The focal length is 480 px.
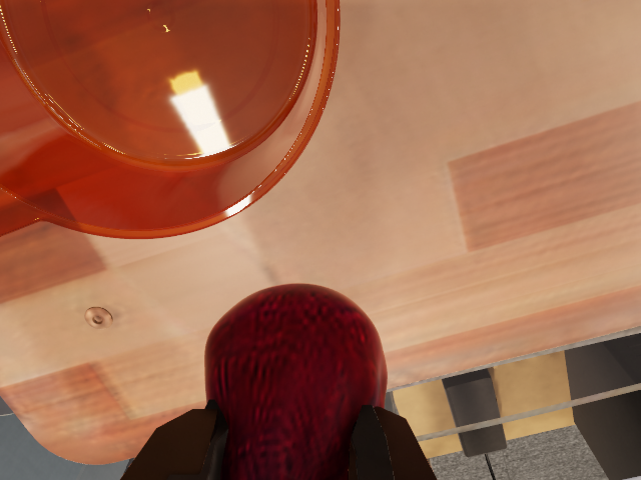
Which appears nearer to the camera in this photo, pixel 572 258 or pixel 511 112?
pixel 511 112

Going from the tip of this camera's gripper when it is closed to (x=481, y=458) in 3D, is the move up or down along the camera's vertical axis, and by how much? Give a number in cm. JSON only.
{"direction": "down", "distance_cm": 39.7}

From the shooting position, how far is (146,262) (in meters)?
0.15

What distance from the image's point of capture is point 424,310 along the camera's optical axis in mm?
155

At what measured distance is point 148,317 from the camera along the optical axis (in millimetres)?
156

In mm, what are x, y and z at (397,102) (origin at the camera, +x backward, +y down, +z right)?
(-125, -36, 20)

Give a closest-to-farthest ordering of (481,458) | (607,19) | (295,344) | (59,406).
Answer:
(295,344) < (607,19) < (59,406) < (481,458)

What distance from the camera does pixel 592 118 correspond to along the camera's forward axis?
127 millimetres

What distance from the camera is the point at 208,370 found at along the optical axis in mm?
101

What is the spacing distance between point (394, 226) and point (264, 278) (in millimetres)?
43

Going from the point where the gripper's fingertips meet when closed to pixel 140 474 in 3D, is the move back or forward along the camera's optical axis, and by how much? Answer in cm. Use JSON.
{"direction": "back", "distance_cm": 2.2}

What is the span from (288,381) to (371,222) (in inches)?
2.50

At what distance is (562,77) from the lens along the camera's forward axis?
122 millimetres

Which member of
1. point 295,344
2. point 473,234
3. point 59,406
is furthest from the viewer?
point 59,406

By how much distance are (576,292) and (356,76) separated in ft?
0.32

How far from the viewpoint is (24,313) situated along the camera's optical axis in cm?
15.5

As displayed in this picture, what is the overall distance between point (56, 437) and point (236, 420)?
132 mm

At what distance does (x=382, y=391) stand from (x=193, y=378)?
8.6 centimetres

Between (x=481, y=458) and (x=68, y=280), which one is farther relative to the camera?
(x=481, y=458)

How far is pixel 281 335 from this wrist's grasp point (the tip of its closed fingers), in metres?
0.02

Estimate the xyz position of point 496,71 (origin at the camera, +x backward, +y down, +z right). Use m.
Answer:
(-0.122, -0.043, 0.045)

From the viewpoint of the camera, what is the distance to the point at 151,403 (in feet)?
0.57

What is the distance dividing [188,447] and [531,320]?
119 mm

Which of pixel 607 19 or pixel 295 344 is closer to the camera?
pixel 295 344

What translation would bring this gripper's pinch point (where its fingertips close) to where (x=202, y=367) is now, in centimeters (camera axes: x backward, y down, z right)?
(-6.7, 0.3, -3.5)

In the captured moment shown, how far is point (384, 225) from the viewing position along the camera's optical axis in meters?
0.14

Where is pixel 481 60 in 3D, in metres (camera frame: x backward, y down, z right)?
(-0.121, -0.045, 0.041)
